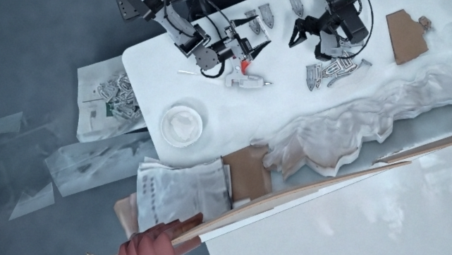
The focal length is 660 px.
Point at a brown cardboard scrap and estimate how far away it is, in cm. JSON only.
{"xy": [402, 30], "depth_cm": 197.1}
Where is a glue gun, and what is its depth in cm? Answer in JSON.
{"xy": [250, 82], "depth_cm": 194.8}
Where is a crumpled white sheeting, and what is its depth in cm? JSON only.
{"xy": [444, 72], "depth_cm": 193.1}
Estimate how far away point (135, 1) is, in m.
1.58
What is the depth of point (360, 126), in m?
1.87
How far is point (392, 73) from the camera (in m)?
1.96
